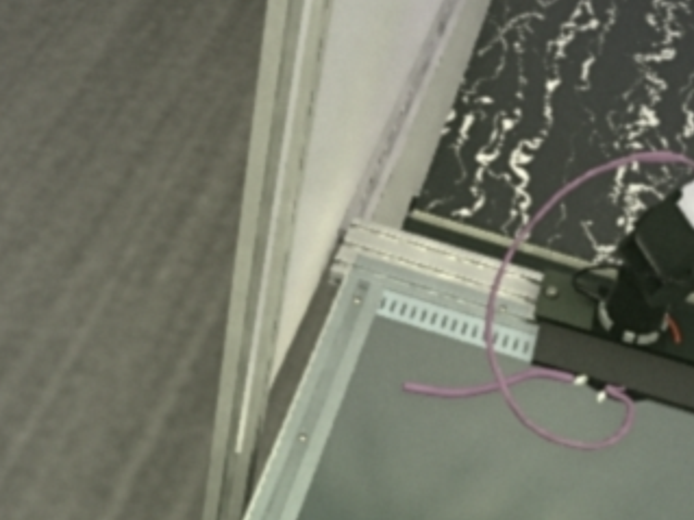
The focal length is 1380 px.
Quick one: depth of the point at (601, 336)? Around 1.41m
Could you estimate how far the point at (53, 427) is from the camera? Around 2.19m
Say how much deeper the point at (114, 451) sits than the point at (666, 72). Around 0.38m
